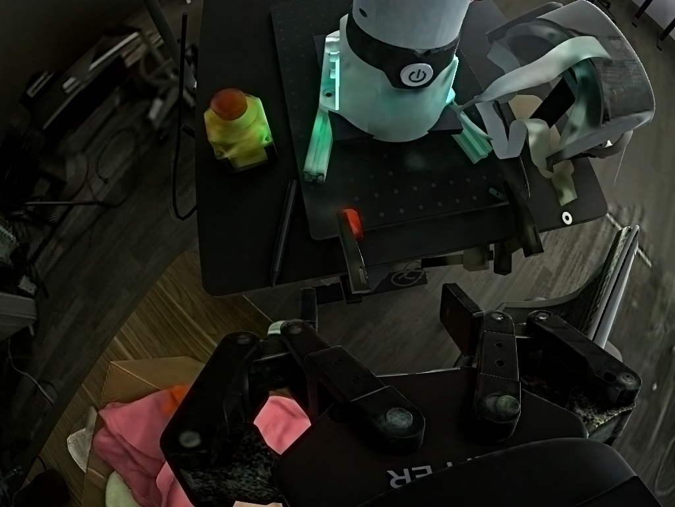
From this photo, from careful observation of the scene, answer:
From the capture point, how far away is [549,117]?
15.72 inches

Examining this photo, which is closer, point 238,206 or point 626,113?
point 626,113

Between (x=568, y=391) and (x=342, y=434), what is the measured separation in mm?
82

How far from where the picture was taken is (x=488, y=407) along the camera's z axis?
0.069 meters

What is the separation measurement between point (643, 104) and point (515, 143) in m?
0.182

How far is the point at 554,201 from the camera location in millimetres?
422

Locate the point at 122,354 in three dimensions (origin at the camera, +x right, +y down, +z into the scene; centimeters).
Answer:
(-47.7, 22.3, 62.0)

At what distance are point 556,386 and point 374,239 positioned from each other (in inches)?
12.49

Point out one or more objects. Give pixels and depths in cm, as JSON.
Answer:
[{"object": "headset", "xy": [542, 29], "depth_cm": 27.1}, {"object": "pen", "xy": [292, 196], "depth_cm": 41.0}, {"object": "stop button", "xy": [245, 114], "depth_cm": 37.0}]

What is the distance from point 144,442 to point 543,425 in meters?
0.416

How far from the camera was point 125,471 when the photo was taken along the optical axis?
1.008ft

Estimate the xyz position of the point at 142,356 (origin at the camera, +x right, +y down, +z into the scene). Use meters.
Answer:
(-0.420, 0.222, 0.621)

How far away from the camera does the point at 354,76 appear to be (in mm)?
327

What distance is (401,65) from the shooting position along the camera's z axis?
280 millimetres

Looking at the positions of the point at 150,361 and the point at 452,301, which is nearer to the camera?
the point at 452,301

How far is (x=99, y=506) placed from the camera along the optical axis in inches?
12.22

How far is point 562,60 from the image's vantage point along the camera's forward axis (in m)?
0.244

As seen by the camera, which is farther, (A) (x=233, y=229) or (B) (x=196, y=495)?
(A) (x=233, y=229)
